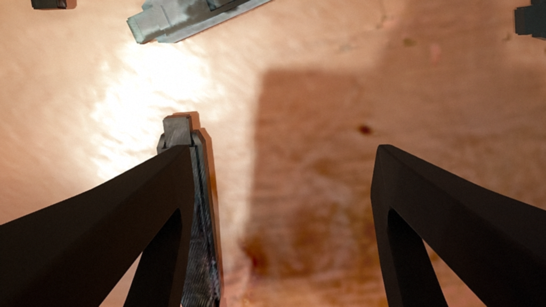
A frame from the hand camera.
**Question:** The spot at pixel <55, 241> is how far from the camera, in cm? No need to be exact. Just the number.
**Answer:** 4

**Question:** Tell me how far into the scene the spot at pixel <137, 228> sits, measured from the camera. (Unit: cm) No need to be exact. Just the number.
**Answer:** 6

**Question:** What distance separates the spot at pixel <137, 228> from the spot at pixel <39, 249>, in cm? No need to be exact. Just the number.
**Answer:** 2

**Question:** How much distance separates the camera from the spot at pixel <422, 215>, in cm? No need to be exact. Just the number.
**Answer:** 7

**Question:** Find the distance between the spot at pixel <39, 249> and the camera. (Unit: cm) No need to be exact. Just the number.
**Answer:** 4

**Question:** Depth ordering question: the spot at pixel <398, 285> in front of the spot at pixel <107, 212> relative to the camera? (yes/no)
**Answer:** No

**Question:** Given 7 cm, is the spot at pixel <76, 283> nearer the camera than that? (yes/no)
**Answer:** Yes

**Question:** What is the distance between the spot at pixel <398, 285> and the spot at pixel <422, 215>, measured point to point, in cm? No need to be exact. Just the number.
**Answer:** 2

